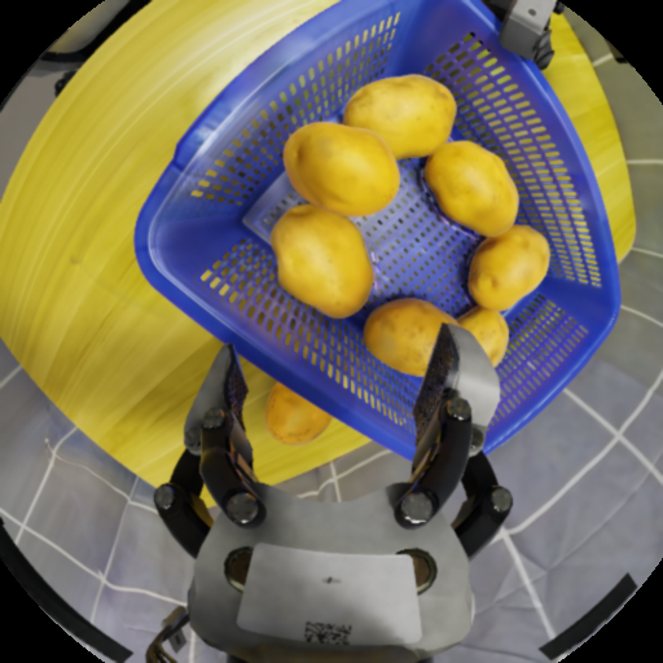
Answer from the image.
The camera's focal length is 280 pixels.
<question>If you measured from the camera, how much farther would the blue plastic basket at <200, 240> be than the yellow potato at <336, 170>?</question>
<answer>approx. 0.040 m</answer>
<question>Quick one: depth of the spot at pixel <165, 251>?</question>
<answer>approx. 0.127 m</answer>
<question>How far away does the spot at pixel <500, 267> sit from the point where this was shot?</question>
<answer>approx. 0.195 m</answer>
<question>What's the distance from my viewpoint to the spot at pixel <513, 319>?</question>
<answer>approx. 0.271 m</answer>
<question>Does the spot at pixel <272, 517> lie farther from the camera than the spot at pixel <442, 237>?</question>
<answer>no</answer>
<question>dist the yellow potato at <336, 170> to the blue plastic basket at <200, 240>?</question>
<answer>approx. 0.099 m</answer>
